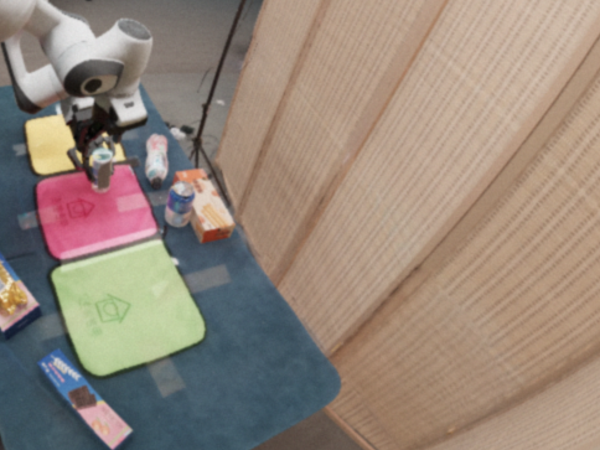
* **range to the green mat at (127, 341):** 70.4 cm
* **distance between the orange biscuit box at (207, 227) and the green mat at (127, 341):** 34.6 cm
* **point (365, 220) to the pink mat at (67, 201) straight line:** 86.9 cm
* **straight-line distance point (53, 203) to point (387, 275):** 93.4 cm
* **dist point (370, 279) to point (410, 376):** 34.9 cm
* **the orange biscuit box at (207, 227) depth estimate:** 93.3 cm
